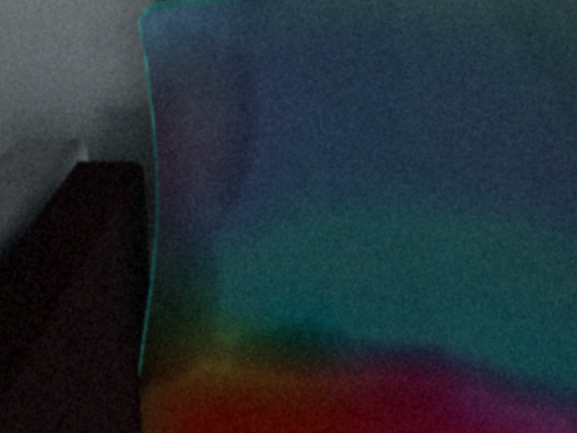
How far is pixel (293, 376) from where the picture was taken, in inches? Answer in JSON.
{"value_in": 2.9}
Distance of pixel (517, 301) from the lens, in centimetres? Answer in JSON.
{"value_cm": 7.2}
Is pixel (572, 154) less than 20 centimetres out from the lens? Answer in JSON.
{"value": true}
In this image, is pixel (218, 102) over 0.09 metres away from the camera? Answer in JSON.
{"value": false}
